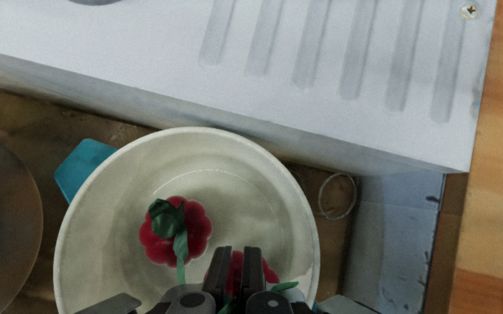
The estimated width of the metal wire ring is 28 millimetres.
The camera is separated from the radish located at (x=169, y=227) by 103 millimetres.
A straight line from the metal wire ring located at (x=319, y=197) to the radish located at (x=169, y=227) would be 116 millimetres long.
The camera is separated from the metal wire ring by 187 millimetres.
